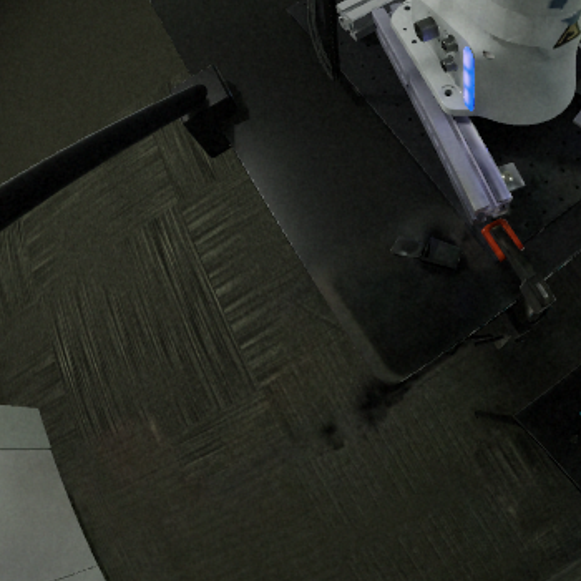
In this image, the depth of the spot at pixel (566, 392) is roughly 0.677m.
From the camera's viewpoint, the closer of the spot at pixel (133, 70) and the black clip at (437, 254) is the black clip at (437, 254).
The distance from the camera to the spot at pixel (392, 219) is 0.502m.
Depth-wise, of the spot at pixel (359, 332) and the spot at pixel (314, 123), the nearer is the spot at pixel (359, 332).
